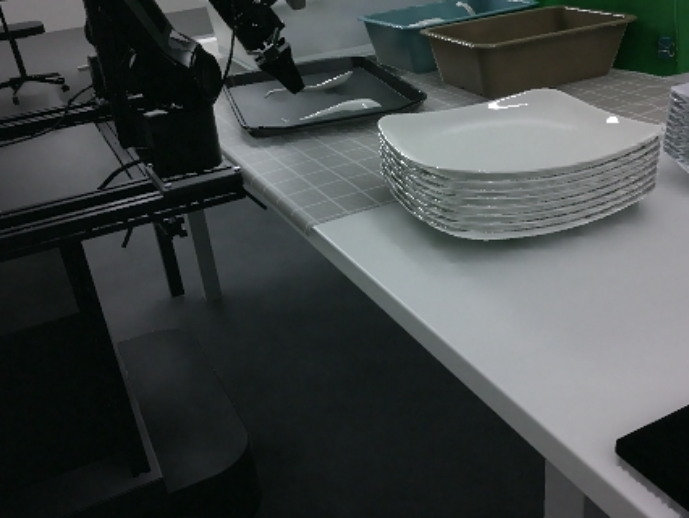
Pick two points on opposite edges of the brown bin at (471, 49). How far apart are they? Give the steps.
Real size ≈ 29.8 cm
Edge pixels: (438, 67), (624, 34)
Size in the image = √((624 − 438)² + (67 − 34)²) = 189 px
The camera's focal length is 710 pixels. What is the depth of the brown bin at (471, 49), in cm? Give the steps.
Distance from the camera = focal length × real size ÷ size in the image = 710 × 29.8 ÷ 189 = 111.9 cm
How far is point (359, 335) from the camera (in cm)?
193.1
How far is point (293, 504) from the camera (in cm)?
141.3
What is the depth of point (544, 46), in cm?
109.2
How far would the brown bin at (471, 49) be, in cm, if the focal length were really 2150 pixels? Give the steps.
Distance from the camera = focal length × real size ÷ size in the image = 2150 × 29.8 ÷ 189 = 339.0 cm
